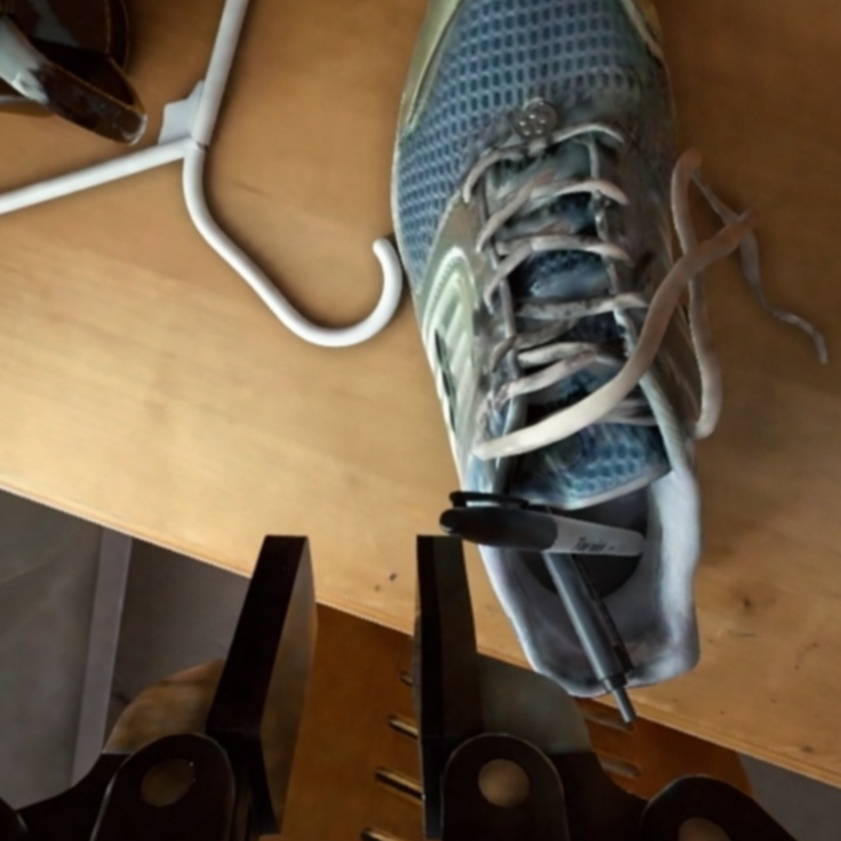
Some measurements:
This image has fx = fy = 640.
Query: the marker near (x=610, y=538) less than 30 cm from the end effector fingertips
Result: Yes.
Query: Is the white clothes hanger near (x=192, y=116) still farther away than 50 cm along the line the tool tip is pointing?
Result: No.
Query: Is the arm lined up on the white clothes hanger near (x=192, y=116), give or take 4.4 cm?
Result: No.
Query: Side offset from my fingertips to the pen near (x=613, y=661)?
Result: 7.4 cm right.
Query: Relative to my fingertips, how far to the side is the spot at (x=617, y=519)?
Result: 9.7 cm right.
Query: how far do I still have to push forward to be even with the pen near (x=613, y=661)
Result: Approx. 5.9 cm.
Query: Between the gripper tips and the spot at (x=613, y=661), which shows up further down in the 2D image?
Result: The spot at (x=613, y=661).
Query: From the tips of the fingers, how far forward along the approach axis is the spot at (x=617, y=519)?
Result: Approx. 13.5 cm.
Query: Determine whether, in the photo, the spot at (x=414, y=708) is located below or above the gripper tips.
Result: Below.
